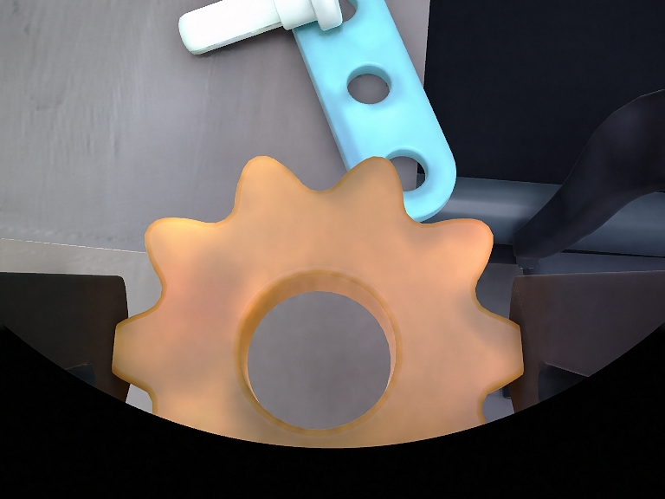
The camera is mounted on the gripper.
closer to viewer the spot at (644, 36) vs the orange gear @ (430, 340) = The orange gear @ (430, 340).
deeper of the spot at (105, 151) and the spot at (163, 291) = The spot at (105, 151).
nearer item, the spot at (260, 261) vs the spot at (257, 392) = The spot at (260, 261).
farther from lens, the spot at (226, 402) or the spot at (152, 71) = The spot at (152, 71).
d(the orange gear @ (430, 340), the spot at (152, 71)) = 21 centimetres.
